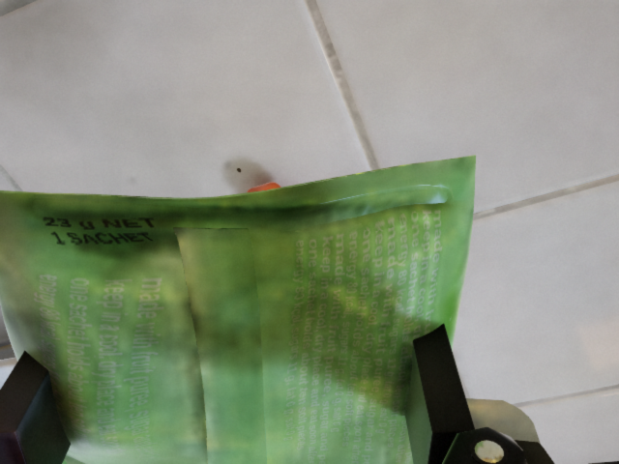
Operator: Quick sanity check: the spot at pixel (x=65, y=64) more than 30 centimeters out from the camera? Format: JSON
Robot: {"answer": false}
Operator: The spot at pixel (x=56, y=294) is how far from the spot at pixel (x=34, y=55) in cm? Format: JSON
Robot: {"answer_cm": 9.1}
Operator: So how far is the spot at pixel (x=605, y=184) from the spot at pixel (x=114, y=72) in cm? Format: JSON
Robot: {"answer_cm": 15.2}
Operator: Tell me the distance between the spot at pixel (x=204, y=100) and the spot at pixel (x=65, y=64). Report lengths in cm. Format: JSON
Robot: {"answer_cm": 3.9}
